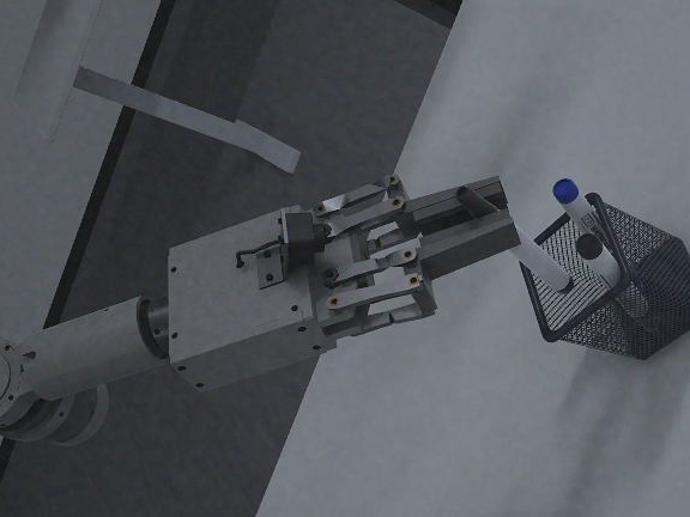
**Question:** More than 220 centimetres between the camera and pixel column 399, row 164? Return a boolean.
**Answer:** False

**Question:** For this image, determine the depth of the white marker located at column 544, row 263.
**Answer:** 57.6 centimetres.

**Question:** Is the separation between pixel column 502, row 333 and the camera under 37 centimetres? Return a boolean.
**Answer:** False

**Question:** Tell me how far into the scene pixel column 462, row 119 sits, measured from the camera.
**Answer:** 90.1 centimetres.

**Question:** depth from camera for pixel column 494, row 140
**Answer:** 85.0 centimetres.

